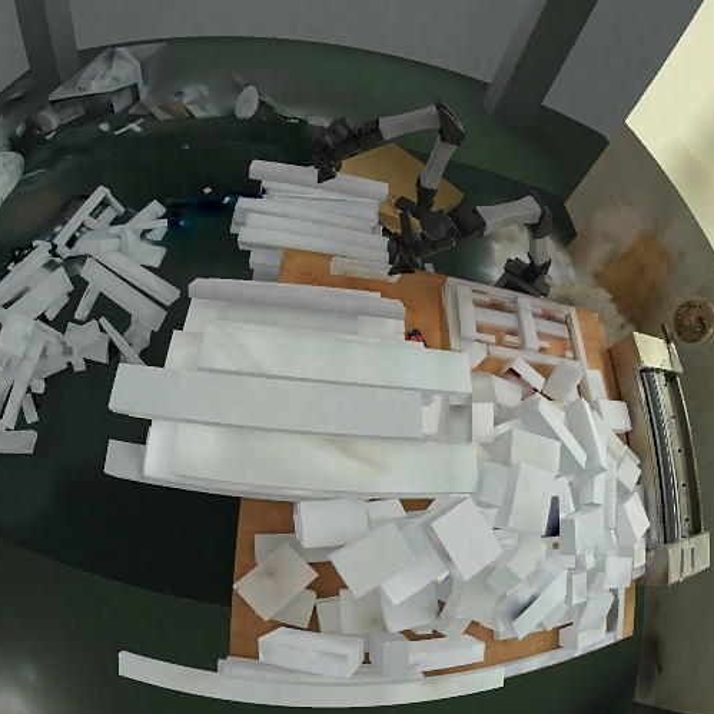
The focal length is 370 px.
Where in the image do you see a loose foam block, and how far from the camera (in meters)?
(588, 618), 0.682 meters

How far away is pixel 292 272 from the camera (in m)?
1.080

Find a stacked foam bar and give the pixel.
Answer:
(232, 452)

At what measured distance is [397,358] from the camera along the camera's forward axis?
0.660 m

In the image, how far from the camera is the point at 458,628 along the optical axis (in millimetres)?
667

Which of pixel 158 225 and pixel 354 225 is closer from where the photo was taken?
pixel 354 225

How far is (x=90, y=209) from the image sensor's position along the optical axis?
160.8 centimetres

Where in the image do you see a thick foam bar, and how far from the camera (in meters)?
(253, 221), 1.127 meters

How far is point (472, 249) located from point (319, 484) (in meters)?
2.045

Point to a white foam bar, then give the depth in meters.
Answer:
[377,272], 1.014 meters

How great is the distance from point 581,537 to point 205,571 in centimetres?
128.7

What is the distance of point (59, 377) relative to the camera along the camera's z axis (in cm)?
138.3

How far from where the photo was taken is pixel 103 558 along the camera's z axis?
1.117 metres

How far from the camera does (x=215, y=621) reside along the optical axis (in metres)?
1.120

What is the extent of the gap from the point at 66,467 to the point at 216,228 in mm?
1456

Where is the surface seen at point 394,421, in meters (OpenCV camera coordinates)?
(0.058, 0.100, 0.576)

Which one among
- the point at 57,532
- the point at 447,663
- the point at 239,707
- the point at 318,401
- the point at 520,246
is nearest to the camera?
the point at 318,401

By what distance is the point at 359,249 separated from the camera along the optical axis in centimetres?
117.7

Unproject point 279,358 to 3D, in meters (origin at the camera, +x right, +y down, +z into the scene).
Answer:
(-0.129, 0.002, 0.617)

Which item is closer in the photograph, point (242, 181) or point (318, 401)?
point (318, 401)

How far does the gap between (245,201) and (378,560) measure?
118.3cm
